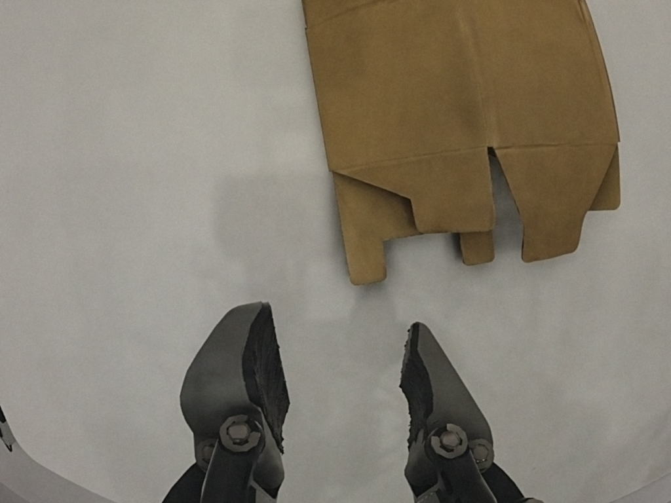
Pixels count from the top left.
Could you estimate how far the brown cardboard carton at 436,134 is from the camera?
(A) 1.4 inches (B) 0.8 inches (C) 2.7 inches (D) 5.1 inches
(D)
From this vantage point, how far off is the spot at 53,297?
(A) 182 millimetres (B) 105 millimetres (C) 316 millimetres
(A)
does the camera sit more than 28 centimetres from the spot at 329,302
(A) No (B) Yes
(A)
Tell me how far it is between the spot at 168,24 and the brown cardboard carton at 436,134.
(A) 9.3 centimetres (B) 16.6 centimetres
(B)
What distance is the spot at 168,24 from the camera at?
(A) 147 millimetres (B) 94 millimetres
(A)
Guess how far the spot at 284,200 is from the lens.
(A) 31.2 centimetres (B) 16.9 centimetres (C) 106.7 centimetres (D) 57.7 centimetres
(B)
